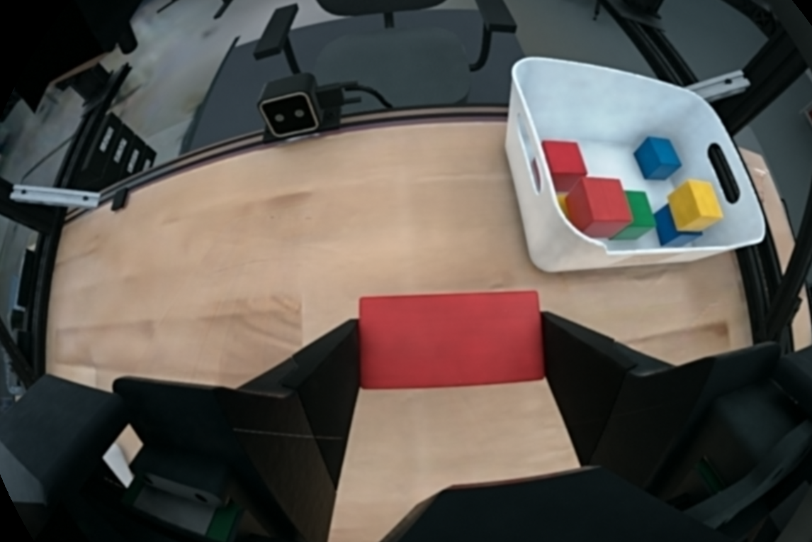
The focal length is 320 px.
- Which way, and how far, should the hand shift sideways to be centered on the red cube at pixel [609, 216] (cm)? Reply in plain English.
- The lateral offset of the red cube at pixel [609, 216] from the gripper fingertips is 9.9 cm to the right.
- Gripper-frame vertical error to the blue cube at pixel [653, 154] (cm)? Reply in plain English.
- For the arm to point straight at the blue cube at pixel [653, 154], its up/down shift in the gripper's own frame is 8.5 cm up.
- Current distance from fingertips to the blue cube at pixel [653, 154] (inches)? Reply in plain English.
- The gap between the jaw tips and the blue cube at pixel [653, 154] is about 9.9 in.
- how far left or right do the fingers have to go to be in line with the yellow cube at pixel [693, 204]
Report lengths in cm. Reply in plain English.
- The lateral offset of the yellow cube at pixel [693, 204] from the gripper fingertips is 18.4 cm to the right.
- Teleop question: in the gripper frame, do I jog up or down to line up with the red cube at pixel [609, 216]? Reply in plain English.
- In the gripper frame, pointing straight at the red cube at pixel [609, 216] requires the gripper to move up.
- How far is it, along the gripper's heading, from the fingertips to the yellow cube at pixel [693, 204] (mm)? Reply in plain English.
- Along the tool axis, the yellow cube at pixel [693, 204] sits beyond the tool tip by 80 mm.
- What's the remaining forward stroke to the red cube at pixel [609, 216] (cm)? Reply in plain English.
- The approach-axis offset between the TCP and the red cube at pixel [609, 216] is 6.8 cm.
